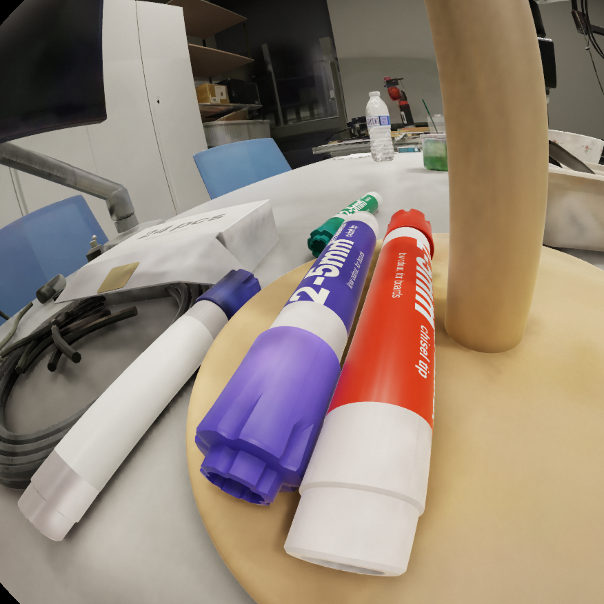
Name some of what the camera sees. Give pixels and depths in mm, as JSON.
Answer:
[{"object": "white marker", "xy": [72, 460], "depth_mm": 50}, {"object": "clear water bottle", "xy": [383, 136], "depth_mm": 657}, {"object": "red marker", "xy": [340, 488], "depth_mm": 28}, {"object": "white cardboard box", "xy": [155, 267], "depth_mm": 127}]

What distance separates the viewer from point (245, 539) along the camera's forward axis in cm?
3.6

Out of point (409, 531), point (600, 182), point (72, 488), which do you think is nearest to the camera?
point (409, 531)

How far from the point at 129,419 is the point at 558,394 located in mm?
105

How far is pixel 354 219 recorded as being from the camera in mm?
115

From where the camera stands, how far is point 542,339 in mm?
58

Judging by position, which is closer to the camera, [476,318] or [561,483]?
[561,483]

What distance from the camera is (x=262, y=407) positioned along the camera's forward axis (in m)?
0.039

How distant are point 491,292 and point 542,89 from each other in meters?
0.044

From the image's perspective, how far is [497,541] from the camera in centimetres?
2.6

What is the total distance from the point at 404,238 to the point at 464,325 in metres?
0.034

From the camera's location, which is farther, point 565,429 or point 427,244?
point 427,244

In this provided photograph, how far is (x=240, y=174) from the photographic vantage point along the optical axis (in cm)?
108.9

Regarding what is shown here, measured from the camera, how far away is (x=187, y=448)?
5.6 centimetres

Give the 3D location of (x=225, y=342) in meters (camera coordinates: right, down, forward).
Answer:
(-0.023, 0.012, 0.087)

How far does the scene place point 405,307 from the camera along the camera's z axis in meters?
0.054

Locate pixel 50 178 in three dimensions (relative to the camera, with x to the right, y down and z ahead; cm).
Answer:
(-34.8, -16.8, 27.4)

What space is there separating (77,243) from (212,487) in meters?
0.875
